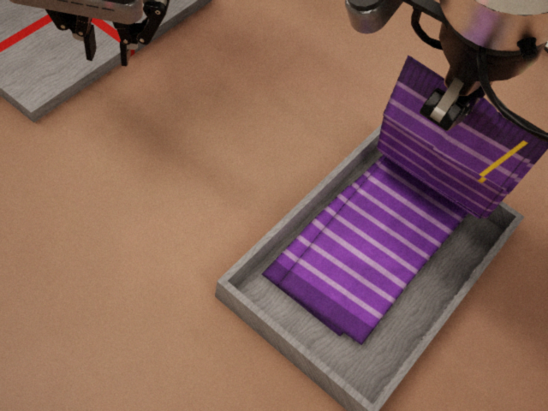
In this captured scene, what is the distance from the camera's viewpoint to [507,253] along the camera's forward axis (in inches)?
32.51

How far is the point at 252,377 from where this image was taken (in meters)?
0.697

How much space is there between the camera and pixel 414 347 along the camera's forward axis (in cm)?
73.5

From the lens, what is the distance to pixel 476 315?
30.43 inches

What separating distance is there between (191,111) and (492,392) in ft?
1.657

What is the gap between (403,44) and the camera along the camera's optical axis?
39.68 inches

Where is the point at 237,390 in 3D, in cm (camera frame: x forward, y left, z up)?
(68.7, 3.8, -19.3)

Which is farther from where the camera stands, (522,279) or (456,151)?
(522,279)

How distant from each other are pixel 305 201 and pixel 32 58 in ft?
1.341

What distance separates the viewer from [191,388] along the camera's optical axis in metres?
0.682

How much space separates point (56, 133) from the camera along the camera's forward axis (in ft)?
2.726

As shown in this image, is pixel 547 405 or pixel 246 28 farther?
pixel 246 28

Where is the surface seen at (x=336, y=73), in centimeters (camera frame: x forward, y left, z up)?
(95.5, -9.0, 19.1)

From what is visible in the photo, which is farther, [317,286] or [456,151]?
[317,286]

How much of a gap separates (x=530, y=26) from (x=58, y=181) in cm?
58.3

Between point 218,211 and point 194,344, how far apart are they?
0.170 metres

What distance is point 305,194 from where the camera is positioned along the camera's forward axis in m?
0.832
